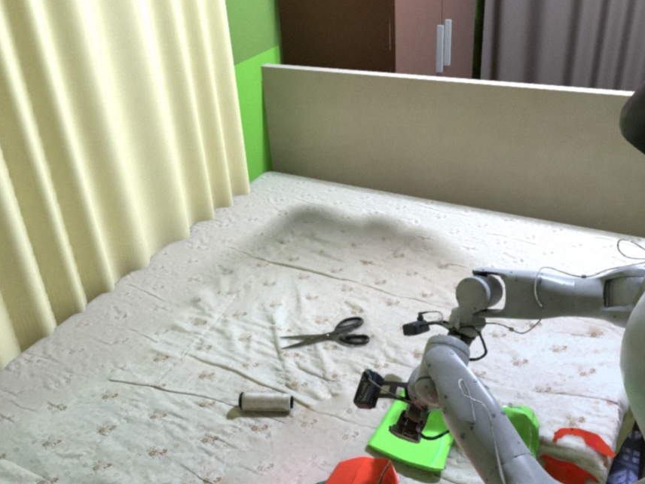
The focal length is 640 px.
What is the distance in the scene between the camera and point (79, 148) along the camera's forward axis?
1786 millimetres

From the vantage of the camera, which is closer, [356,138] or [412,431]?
[412,431]

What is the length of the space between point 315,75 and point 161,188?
73.3 cm

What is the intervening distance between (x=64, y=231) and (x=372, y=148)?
1.15 metres

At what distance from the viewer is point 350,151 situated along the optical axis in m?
2.47

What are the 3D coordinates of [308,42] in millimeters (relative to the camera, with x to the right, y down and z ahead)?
(-54, -775, 2480)

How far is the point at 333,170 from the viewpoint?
2552mm

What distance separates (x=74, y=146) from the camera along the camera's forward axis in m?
1.74

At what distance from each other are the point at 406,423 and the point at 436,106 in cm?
131.8

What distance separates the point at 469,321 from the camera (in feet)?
4.67

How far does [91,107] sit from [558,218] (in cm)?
154.8

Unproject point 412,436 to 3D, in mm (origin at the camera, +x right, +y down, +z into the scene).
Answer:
(167, 360, 1208)

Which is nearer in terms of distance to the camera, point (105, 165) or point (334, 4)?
point (105, 165)

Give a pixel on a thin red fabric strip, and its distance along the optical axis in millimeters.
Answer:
(597,443), 1371 millimeters

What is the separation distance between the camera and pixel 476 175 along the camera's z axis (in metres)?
2.28

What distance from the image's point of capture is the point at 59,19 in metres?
1.62

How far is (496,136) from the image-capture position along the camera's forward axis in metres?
2.17

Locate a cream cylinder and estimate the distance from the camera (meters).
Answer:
[250,398], 1.476 meters

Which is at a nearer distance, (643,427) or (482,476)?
(643,427)
